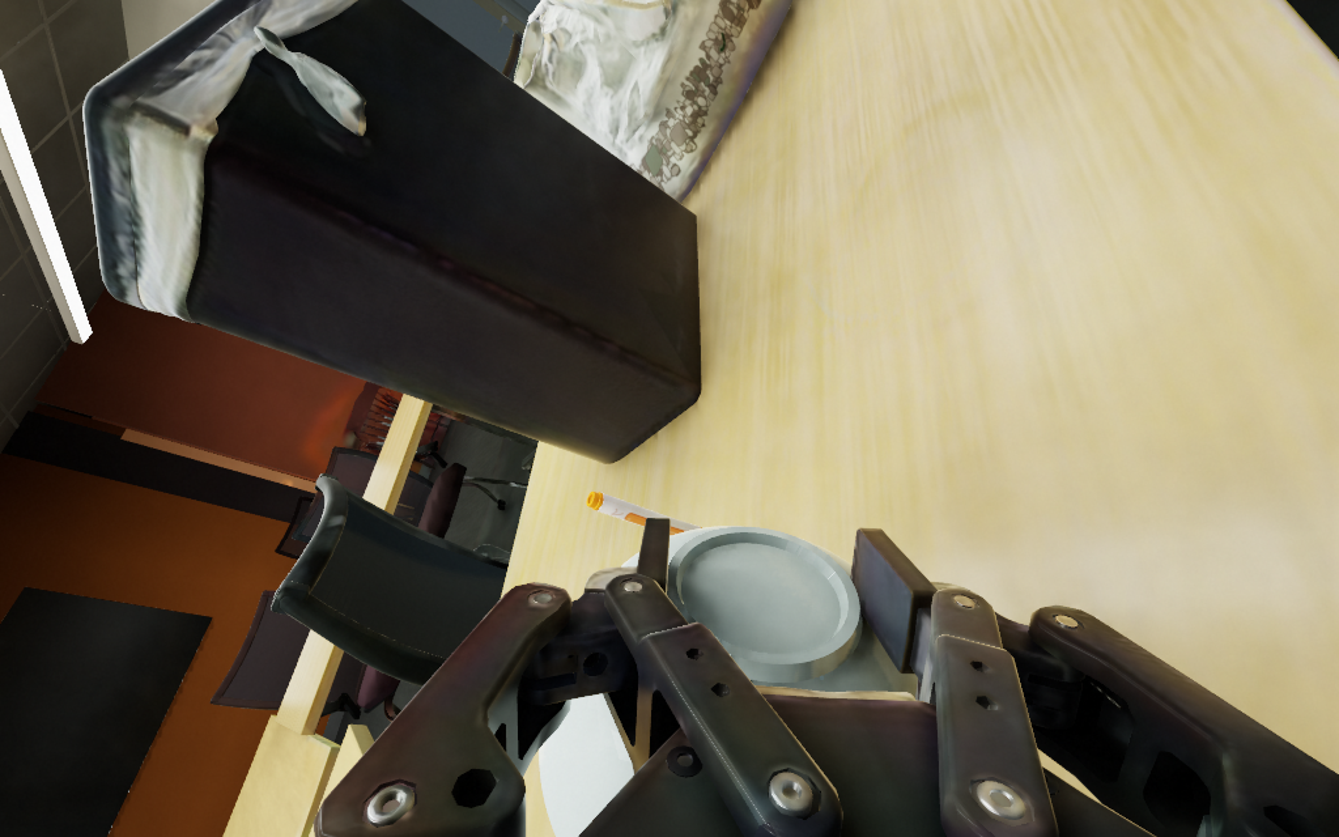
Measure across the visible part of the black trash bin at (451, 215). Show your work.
True span ≈ 31.6 cm
Edge pixels: (349, 375), (461, 43)
Apparent span = √((461 − 349)² + (375 − 43)²) = 350 px
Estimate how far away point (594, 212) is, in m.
0.517
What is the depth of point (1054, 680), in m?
0.114
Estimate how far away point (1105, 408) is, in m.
0.229
